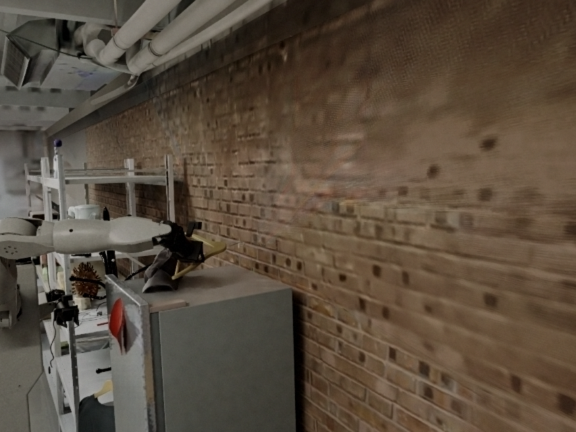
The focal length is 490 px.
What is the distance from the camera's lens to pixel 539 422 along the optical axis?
106.7 centimetres

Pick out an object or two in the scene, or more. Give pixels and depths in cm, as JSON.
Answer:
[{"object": "empty light wooden hanger", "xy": [218, 247], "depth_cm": 177.9}, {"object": "red curved sheet", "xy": [113, 328], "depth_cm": 173.3}]

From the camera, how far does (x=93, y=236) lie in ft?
4.653

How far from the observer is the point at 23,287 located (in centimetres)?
183.2

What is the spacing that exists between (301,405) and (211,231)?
3.412 ft

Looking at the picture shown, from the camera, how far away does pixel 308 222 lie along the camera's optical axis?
1.784m

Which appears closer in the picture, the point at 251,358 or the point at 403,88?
the point at 403,88

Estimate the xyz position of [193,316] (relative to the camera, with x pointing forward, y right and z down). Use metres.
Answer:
(1.580, -0.304, 0.323)

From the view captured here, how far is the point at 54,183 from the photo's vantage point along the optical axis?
2.723 m

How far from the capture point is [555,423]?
1037 mm

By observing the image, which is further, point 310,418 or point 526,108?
point 310,418

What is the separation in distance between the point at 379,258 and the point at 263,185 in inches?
29.16

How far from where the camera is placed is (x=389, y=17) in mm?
1366

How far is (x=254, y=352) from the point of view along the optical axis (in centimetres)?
171.3

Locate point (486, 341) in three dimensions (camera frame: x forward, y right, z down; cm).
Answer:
(116.9, 46.8, 29.5)

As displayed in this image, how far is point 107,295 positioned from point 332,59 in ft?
3.952

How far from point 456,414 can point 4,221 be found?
133.1cm

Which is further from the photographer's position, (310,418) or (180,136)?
(180,136)
